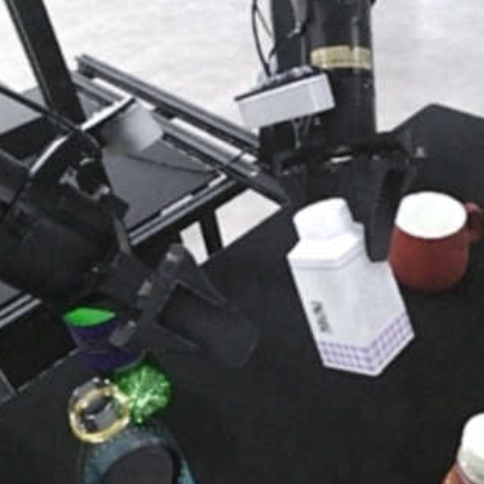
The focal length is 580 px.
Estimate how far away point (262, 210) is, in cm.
205.4
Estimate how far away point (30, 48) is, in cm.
61.3
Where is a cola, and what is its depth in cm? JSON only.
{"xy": [121, 453], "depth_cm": 32.4}
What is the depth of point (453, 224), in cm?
68.8
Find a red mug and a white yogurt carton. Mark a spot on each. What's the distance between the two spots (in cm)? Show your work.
Red mug: pixel (435, 238), depth ≈ 61.8 cm
White yogurt carton: pixel (349, 318), depth ≈ 42.3 cm
Difference in the image plane ≈ 11.7 cm
Depth difference = 61.8 - 42.3 = 19.5 cm
Straight-line distance = √(difference in the image plane² + depth difference²) = √(11.7² + 19.5²) = 22.7 cm
